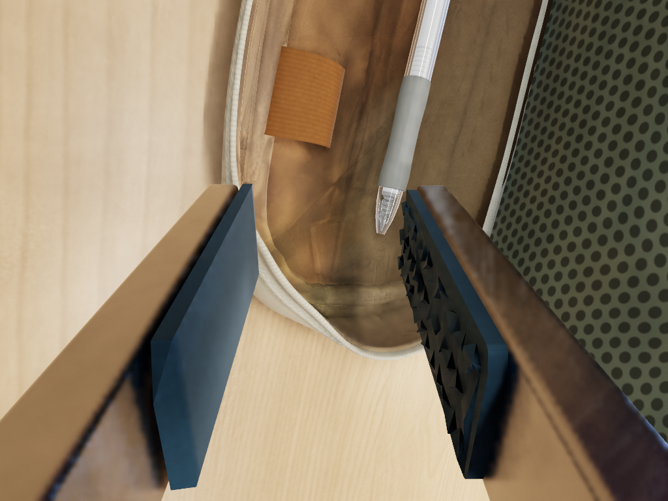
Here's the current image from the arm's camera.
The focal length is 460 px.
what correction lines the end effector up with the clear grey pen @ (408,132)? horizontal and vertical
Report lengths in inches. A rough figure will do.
Right: 1 inch, up: 0 inches

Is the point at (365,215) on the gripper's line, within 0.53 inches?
Nope

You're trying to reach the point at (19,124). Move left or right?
Left

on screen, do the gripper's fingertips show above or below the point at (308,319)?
Above

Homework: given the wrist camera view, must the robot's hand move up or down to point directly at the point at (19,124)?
Up

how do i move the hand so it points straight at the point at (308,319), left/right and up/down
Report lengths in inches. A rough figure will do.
Left: 0 inches, down: 2 inches

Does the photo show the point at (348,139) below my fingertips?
Nope

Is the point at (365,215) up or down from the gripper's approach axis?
Down

